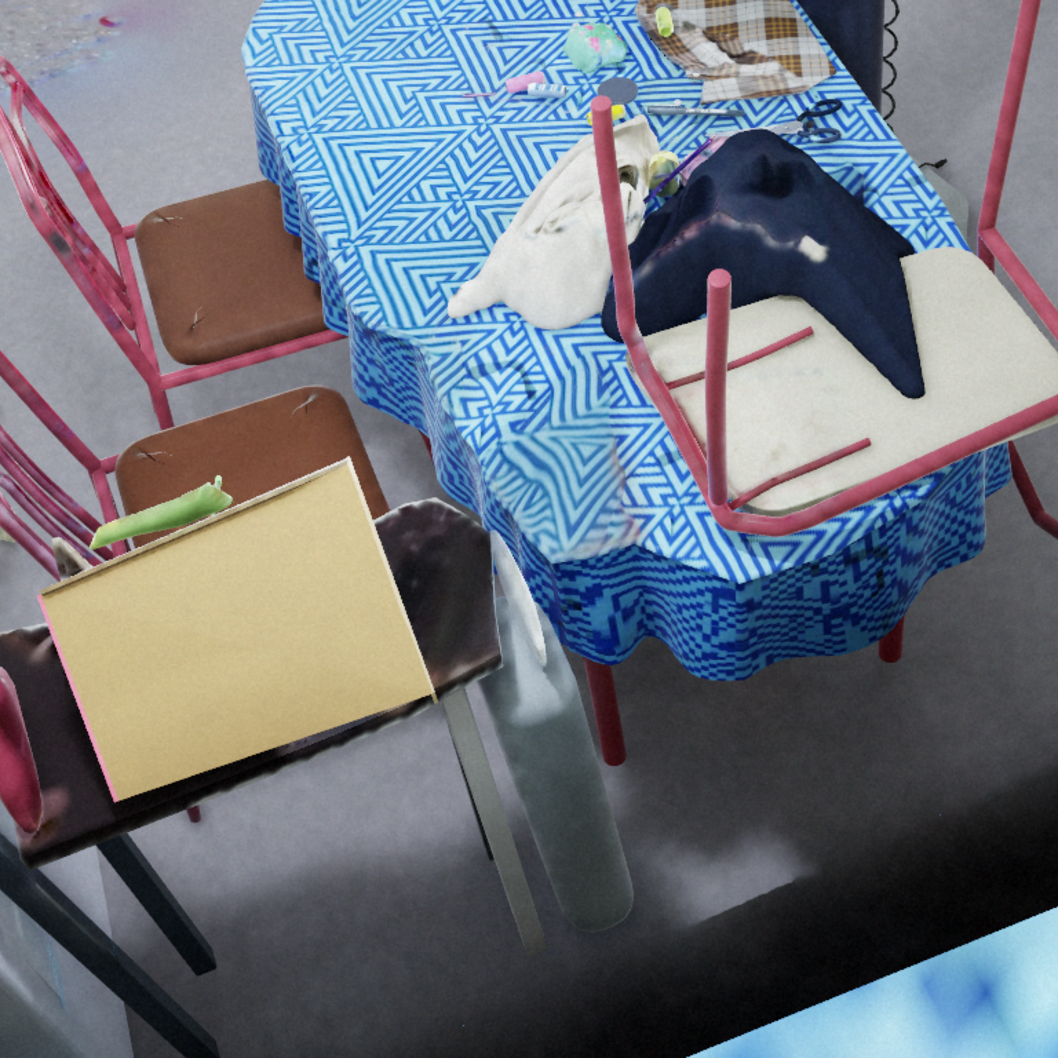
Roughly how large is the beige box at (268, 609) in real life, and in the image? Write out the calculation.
True span ≈ 37.1 cm
Edge pixels: (68, 682), (389, 566)
Span in pixels = √((389 - 68)² + (682 - 566)²) = 341 px
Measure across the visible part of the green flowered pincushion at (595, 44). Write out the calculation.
True span ≈ 8.9 cm
Edge pixels: (567, 55), (619, 36)
Span in pixels = √((619 - 567)² + (55 - 36)²) = 55 px
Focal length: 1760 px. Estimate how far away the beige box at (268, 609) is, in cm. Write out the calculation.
Distance = focal length × true span / span in pixels = 1760 × 37.1 / 341 = 191.5 cm
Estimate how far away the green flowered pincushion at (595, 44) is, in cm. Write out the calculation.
Distance = focal length × true span / span in pixels = 1760 × 8.9 / 55 = 284.8 cm
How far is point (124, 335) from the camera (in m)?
2.75
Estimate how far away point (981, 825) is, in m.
2.79
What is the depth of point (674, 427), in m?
2.23
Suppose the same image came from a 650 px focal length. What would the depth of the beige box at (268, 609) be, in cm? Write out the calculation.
Distance = focal length × true span / span in pixels = 650 × 37.1 / 341 = 70.7 cm
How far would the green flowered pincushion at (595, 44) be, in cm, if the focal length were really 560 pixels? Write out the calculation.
Distance = focal length × true span / span in pixels = 560 × 8.9 / 55 = 90.6 cm
